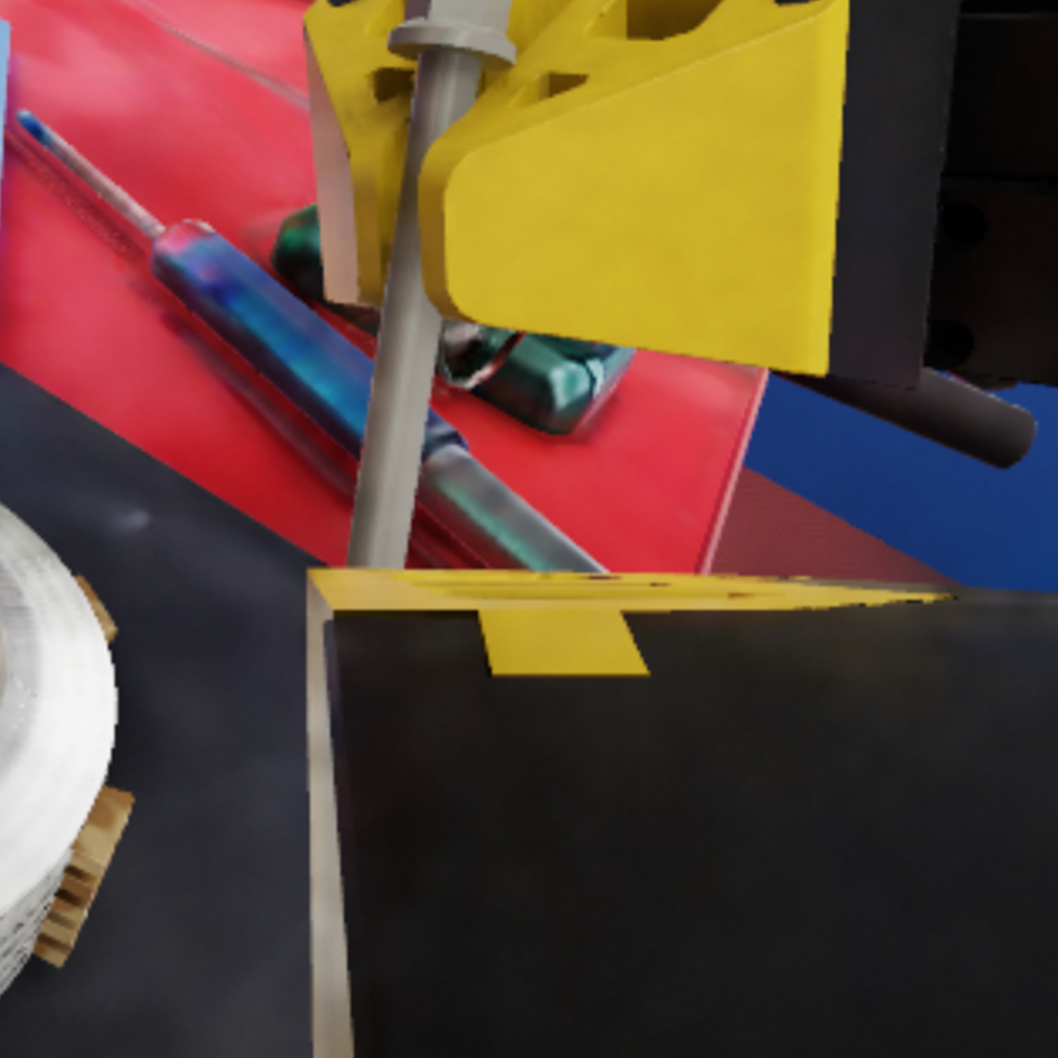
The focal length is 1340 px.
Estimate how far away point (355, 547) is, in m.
0.122
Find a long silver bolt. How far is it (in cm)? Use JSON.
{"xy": [449, 8], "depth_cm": 11.5}
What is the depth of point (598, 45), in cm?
12.0
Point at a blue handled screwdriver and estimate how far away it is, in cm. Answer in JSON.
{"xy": [288, 345], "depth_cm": 34.6}
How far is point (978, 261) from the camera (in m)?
0.163
